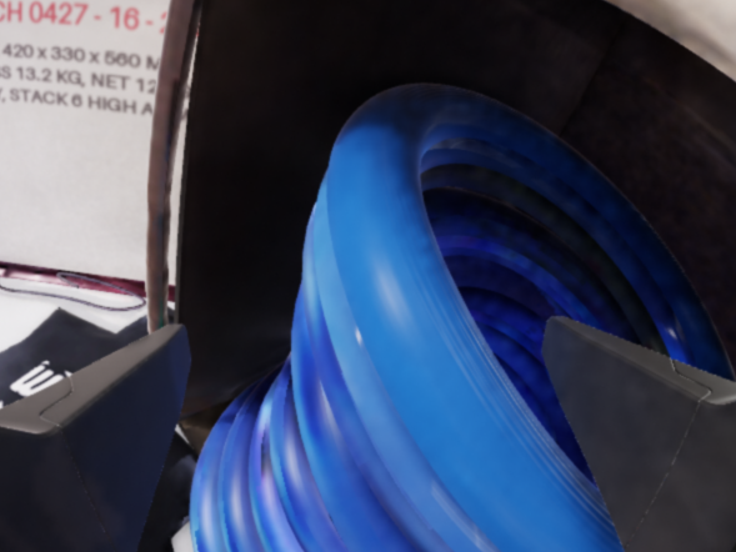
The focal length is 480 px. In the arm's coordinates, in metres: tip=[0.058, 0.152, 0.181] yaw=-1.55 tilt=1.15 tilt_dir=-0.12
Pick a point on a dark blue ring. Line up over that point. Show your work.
Dark blue ring: at (546, 307)
Spot straight below the gripper: (238, 537)
Error right in the image ≈ 0.233 m
Error up in the image ≈ 0.174 m
Image right, in the arm's axes = (cos(yaw), sin(yaw)) = (cos(-1.55), sin(-1.55)) = (0.021, -1.000)
Image up, in the arm's axes = (-sin(yaw), cos(yaw)) = (1.000, 0.021)
Move = error right × image right + error up × image up = 0.233 × (0.021, -1.000) + 0.174 × (1.000, 0.021) = (0.179, -0.229) m
Target = tip + move = (0.058, 0.152) + (0.179, -0.229) = (0.237, -0.077) m
Distance to move = √(0.179² + (-0.229)²) = 0.291 m
Lined up to begin with (within 0.02 m)? 0.291 ≥ 0.02, so no
